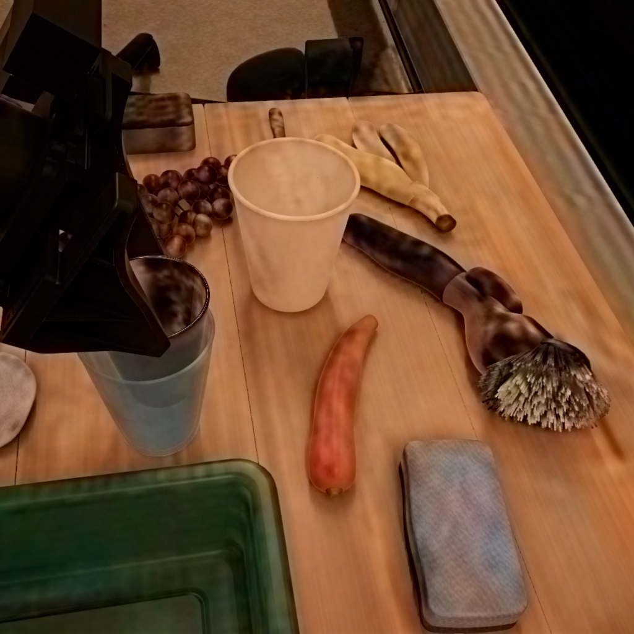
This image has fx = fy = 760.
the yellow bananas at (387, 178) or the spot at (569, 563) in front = spot at (569, 563)
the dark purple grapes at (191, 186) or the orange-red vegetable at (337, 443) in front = orange-red vegetable
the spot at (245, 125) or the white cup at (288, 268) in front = white cup at (288, 268)
